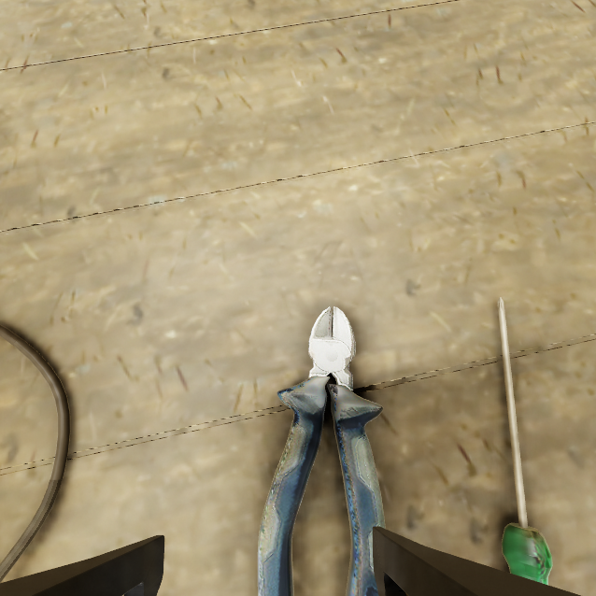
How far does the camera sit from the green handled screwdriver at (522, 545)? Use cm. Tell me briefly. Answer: The camera is separated from the green handled screwdriver at (522, 545) by 15.2 cm.
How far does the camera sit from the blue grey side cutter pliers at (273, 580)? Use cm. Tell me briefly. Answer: The camera is separated from the blue grey side cutter pliers at (273, 580) by 14.7 cm.
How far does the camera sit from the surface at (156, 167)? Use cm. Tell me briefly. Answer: The camera is separated from the surface at (156, 167) by 23.4 cm.
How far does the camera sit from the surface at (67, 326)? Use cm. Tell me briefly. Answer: The camera is separated from the surface at (67, 326) by 20.0 cm.
